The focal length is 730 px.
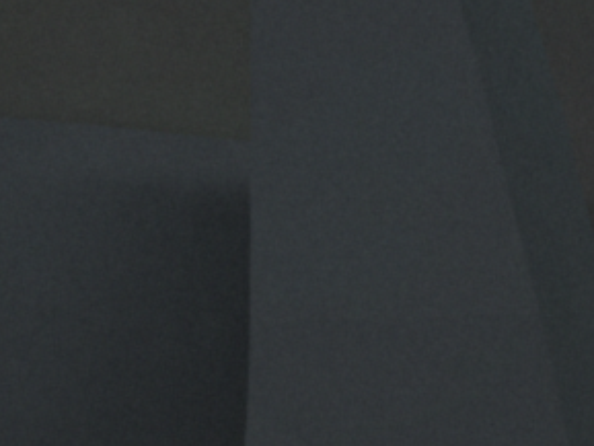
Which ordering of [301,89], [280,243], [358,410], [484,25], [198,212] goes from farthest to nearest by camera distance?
[198,212] → [484,25] → [301,89] → [280,243] → [358,410]

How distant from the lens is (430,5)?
18.9cm

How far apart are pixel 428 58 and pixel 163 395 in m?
0.166

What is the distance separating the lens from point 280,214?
15.0cm

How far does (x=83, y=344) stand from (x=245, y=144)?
11.7 cm

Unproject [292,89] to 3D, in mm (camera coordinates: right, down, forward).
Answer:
(-1, -31, 174)

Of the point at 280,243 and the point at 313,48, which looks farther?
the point at 313,48

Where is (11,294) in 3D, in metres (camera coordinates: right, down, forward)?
(-0.118, 0.029, 0.294)

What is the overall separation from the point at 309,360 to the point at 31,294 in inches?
7.85

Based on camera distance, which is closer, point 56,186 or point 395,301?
point 395,301

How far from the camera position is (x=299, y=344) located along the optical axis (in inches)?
5.15

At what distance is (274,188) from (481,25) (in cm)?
7.8

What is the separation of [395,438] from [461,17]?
0.109m

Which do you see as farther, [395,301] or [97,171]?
[97,171]

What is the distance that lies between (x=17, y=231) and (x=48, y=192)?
0.90 inches

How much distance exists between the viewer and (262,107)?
0.171 metres

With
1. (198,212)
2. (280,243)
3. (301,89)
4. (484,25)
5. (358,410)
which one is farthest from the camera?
(198,212)

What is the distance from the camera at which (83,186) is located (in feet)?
1.060

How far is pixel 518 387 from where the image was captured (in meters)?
0.124

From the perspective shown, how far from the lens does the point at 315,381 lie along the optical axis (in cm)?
12.7

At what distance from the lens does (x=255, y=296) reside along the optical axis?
0.449ft

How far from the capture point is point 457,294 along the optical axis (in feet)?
0.442

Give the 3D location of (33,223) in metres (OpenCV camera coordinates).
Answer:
(-0.114, 0.000, 0.312)
